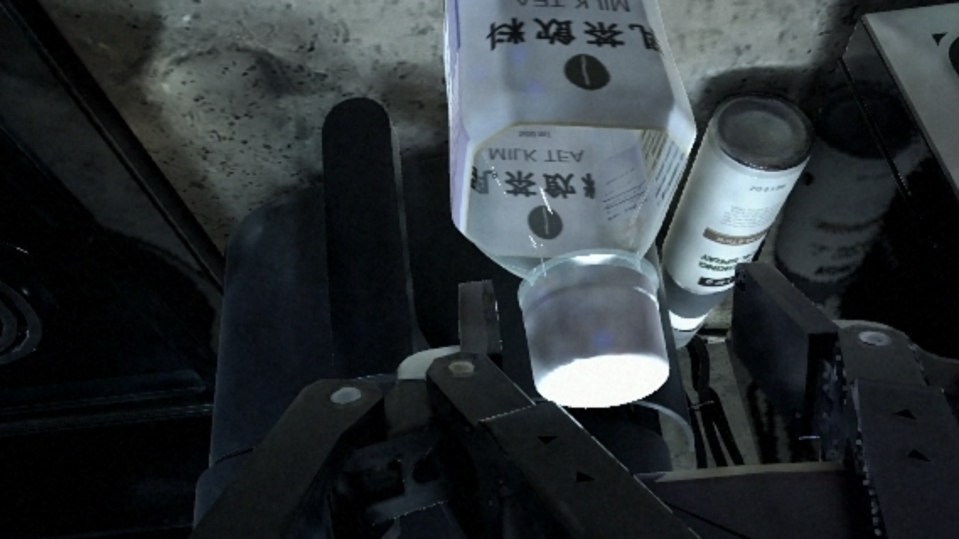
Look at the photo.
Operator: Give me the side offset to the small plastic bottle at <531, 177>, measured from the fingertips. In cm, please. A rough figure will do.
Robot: 2cm left
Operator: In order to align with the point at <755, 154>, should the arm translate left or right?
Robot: right
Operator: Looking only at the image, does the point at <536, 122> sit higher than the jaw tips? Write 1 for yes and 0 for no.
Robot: 1
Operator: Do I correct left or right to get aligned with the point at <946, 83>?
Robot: right
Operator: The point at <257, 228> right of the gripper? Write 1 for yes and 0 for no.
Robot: 0
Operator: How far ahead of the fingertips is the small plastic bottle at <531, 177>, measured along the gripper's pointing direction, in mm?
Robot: 10mm
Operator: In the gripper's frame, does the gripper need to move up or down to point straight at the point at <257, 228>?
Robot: down
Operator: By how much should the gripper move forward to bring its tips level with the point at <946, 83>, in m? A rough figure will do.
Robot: 0.14m
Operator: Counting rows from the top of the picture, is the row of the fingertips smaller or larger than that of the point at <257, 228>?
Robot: larger
